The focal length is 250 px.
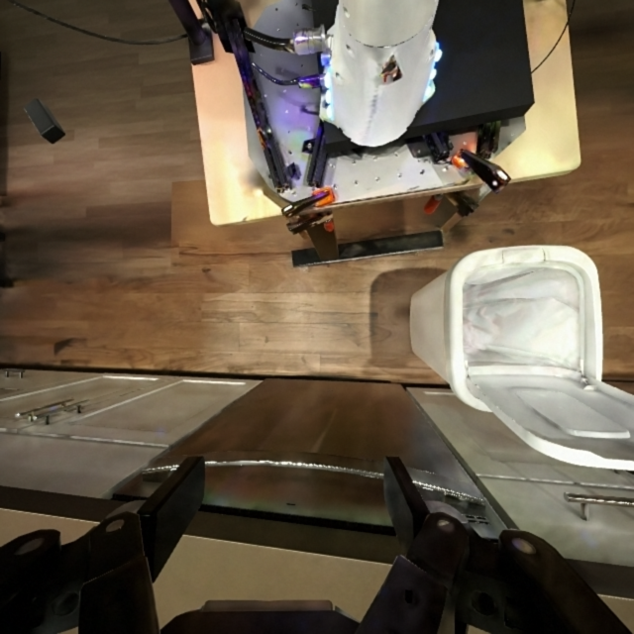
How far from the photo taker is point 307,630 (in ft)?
0.169

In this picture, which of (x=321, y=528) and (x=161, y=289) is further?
(x=161, y=289)

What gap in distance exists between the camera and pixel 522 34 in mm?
382

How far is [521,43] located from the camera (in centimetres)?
38.2

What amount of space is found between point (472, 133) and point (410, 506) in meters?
0.578

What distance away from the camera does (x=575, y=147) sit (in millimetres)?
427

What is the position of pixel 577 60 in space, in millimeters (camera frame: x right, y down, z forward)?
(1123, -1105, 1068)

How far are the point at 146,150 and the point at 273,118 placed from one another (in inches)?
52.06

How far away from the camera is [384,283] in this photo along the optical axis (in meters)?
1.173

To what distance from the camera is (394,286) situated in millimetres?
1167

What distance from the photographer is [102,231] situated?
54.58 inches

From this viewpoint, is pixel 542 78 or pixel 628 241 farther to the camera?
pixel 628 241

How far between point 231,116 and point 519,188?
123.4 cm

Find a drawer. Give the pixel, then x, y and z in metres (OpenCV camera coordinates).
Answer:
(48, 377), at (-1.239, 0.281, 1.141)

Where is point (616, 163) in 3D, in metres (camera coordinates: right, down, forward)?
(1.266, -0.647, 1.046)

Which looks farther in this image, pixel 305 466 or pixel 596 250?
pixel 596 250

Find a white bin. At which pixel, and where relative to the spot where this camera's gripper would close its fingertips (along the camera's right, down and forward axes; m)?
[585,404], offset (0.537, 0.096, 0.353)

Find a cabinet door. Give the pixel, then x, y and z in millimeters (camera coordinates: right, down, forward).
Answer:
(180, 404), at (-453, 292, 823)

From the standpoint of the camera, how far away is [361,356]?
46.70 inches

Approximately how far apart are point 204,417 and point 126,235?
4.047 feet
